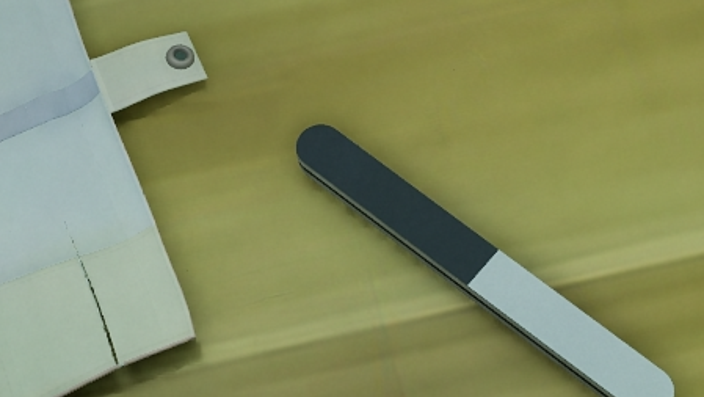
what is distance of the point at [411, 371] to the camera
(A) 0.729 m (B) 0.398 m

A

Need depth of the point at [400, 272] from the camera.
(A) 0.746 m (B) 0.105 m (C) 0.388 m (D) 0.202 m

A

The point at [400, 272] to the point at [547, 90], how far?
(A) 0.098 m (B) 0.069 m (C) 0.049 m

A

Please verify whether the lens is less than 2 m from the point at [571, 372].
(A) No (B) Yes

B

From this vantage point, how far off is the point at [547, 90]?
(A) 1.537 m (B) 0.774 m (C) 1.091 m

B

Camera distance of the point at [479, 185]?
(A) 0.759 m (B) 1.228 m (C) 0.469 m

A

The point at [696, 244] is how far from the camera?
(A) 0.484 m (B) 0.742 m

B

